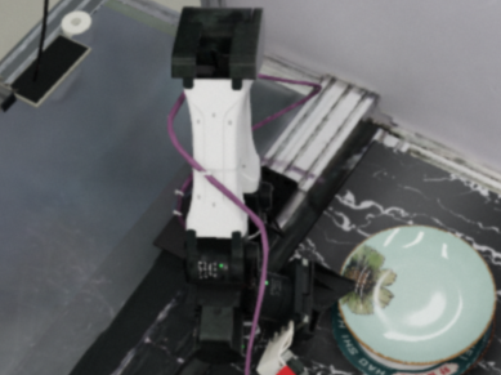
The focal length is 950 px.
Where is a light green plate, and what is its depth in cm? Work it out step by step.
Pixel: (420, 300)
Edge pixels: (345, 295), (495, 295)
Apparent size = 495 − 345 = 150 px
Physical size ≈ 18.8 cm
Depth = focal length × physical size ÷ apparent size = 950 × 18.8 ÷ 150 = 119.1 cm
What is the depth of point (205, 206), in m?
1.040
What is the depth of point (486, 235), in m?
1.327
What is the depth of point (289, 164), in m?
1.424
